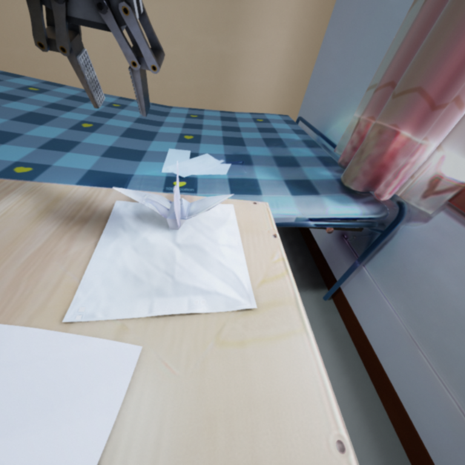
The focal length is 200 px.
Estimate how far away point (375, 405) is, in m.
0.78
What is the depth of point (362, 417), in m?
0.74
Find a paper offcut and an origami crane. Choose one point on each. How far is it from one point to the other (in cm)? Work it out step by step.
Paper offcut: at (196, 168), depth ≈ 75.3 cm
Origami crane: at (186, 209), depth ≈ 32.1 cm
Difference across the image ≈ 21.4 cm
Depth difference = 75.3 - 32.1 = 43.2 cm
Distance = √(difference across the image² + depth difference²) = √(21.4² + 43.2²) = 48.2 cm
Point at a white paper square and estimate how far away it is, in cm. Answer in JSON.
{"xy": [134, 269], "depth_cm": 26.3}
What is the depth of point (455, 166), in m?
0.56
